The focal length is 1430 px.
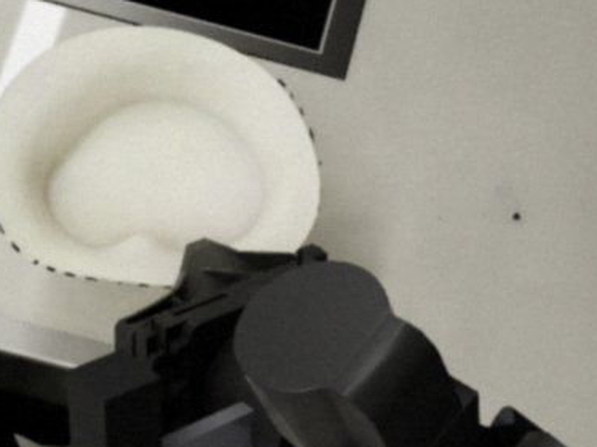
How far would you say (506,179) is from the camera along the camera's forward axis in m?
0.805

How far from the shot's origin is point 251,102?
732 mm

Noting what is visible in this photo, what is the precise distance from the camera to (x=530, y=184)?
2.643 ft

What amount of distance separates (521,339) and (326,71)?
188 mm

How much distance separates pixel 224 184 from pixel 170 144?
3.5cm

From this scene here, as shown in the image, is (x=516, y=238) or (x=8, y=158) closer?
(x=8, y=158)

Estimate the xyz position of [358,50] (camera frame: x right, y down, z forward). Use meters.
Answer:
(0.034, -0.099, 0.828)

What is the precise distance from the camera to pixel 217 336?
588 millimetres

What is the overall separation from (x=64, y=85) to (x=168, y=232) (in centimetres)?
8.8

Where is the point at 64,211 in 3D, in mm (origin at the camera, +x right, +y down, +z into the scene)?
(-116, -6, 712)

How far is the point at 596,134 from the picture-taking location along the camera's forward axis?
0.821 metres

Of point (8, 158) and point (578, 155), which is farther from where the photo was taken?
point (578, 155)

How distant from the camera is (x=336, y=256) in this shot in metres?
0.778

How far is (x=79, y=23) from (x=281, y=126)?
0.160 m

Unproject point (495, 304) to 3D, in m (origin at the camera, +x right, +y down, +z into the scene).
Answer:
(0.107, 0.044, 0.776)

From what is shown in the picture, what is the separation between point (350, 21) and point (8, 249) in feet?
0.771

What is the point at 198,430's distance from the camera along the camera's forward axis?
56.0cm

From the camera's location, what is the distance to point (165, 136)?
74.1 centimetres

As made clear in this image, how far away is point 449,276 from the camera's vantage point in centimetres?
78.0

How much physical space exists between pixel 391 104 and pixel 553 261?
0.417ft
